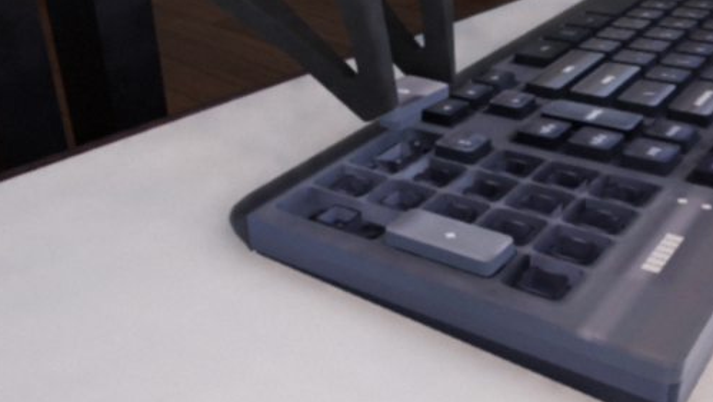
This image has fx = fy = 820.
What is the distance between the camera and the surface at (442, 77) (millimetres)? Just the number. 286
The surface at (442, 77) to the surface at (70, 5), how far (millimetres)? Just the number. 454
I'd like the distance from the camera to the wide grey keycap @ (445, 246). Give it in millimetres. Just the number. 222
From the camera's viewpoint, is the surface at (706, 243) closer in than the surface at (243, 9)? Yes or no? yes
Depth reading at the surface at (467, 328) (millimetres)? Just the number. 215
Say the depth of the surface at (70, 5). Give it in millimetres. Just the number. 644
